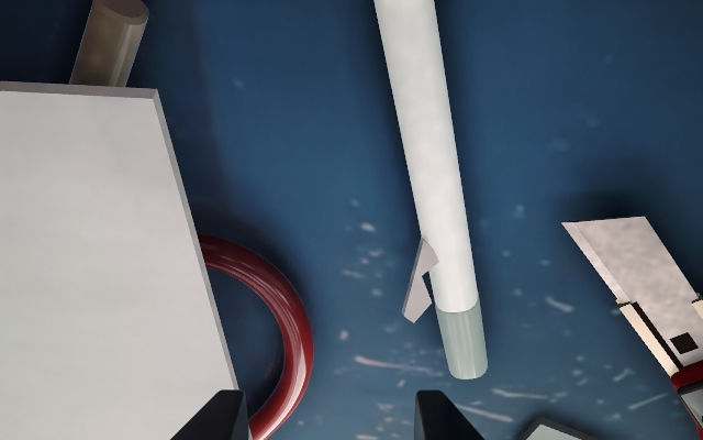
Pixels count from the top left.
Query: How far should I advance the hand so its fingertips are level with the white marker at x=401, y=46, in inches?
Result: Roughly 2.4 inches.
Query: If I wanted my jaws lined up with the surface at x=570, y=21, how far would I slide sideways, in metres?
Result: 0.049 metres to the right or so.
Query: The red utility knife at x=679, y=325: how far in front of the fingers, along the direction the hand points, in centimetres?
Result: Approximately 6.8 centimetres.
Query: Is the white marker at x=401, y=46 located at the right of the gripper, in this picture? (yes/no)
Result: Yes.
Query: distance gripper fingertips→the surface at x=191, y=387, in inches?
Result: 3.6 inches.
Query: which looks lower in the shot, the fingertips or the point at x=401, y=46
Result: In the shot, the fingertips appear lower than the point at x=401, y=46.
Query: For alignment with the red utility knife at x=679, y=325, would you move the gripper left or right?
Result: Right, as far as I can tell.
